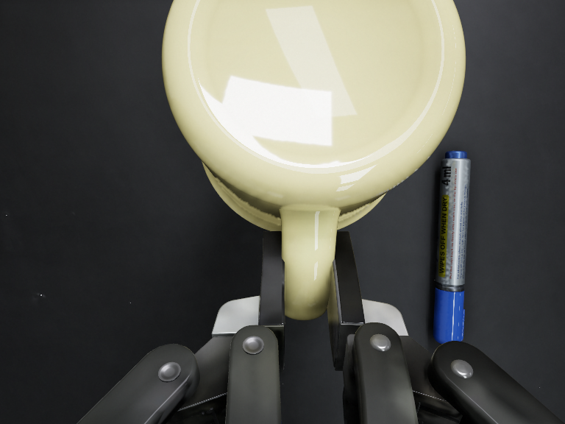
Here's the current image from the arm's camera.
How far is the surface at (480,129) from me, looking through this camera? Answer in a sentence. It's 27.5 cm away.
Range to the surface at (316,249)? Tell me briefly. Roughly 12.0 cm from the viewpoint.
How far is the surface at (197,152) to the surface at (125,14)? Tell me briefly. 20.7 cm
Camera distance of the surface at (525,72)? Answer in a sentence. The surface at (525,72) sits about 27.3 cm away.
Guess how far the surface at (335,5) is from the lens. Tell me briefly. Close to 11.3 cm.
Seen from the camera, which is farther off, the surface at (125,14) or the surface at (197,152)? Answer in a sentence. The surface at (125,14) is deeper.
